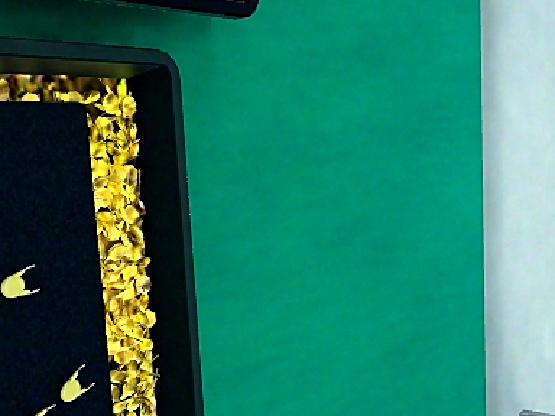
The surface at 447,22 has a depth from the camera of 0.485 m.
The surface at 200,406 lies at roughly 0.270 m from the camera.
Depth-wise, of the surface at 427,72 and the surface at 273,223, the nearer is the surface at 273,223.
